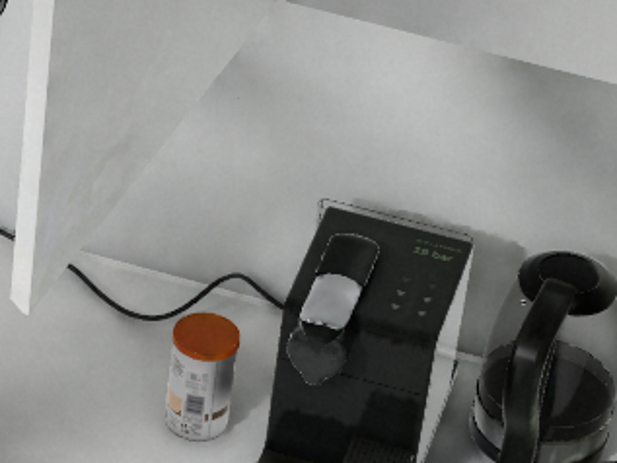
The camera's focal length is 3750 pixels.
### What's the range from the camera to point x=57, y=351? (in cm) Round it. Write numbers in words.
four hundred thirty-six centimetres

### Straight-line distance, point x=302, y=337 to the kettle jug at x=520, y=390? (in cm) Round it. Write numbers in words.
twenty-six centimetres

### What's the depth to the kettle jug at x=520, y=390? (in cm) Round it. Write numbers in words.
four hundred fourteen centimetres

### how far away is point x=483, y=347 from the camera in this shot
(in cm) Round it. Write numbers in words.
four hundred forty-two centimetres

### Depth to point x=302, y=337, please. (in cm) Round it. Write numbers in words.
four hundred seven centimetres

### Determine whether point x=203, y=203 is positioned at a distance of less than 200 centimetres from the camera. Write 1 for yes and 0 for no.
0

